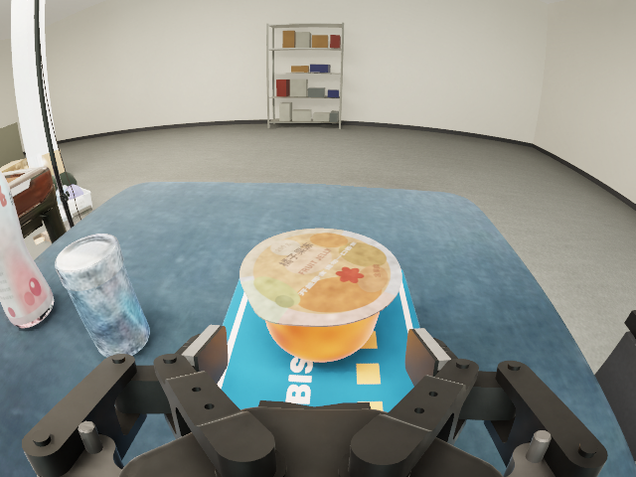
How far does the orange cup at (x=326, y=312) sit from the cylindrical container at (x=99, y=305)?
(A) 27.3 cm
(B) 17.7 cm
B
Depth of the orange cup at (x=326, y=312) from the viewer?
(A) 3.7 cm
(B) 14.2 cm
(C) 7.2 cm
B
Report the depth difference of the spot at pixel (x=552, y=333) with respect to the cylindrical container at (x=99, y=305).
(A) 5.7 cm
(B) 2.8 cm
A
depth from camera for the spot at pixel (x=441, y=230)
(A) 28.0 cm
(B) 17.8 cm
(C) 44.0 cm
C
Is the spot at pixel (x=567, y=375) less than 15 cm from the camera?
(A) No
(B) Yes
A
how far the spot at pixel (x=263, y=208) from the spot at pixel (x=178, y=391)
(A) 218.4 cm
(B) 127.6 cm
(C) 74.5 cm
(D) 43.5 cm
D
